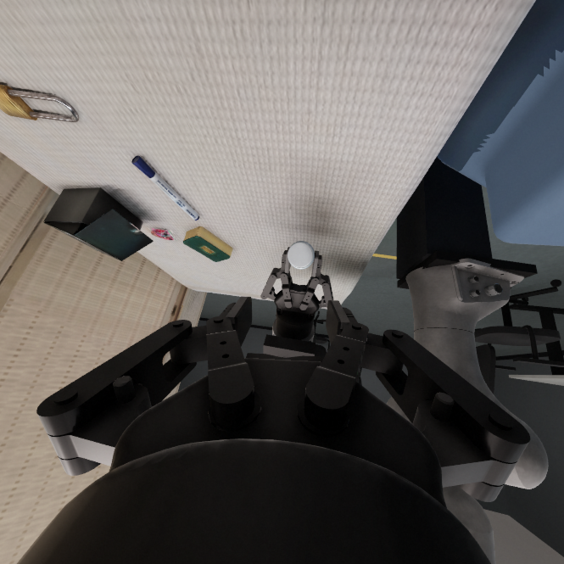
- Does the black box at pixel (x=74, y=211) appear deeper in the image than the brass padlock at pixel (x=13, y=100)?
- Yes.
- The brass padlock at pixel (x=13, y=100) and the black box at pixel (x=74, y=211): distance?
- About 17.9 centimetres.
- Distance, pixel (x=391, y=132) to pixel (x=114, y=68)?
- About 31.6 centimetres.
- Where along the depth axis is pixel (x=343, y=79), counting from the camera?
- About 22.5 centimetres.
- Estimate depth: pixel (x=105, y=57).
- About 25.5 centimetres.
